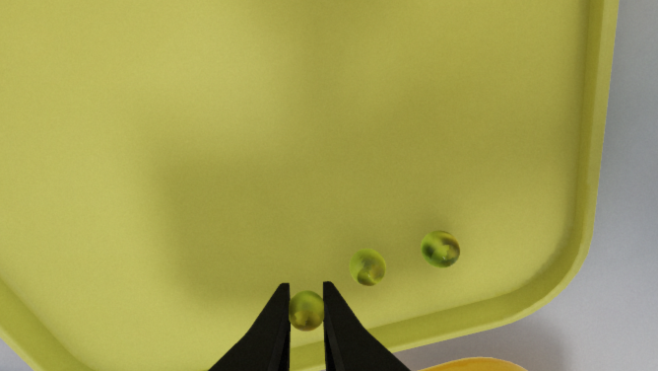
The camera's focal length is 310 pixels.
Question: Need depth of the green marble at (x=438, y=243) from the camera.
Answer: 10.6 cm, roughly.

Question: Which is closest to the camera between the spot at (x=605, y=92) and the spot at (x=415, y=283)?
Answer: Looks like the spot at (x=605, y=92).

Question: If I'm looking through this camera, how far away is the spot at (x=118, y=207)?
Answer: Depth: 10.2 cm.

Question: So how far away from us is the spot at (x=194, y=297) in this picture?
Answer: About 12.1 cm from the camera.

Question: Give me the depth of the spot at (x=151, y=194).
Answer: 10.1 cm, roughly.

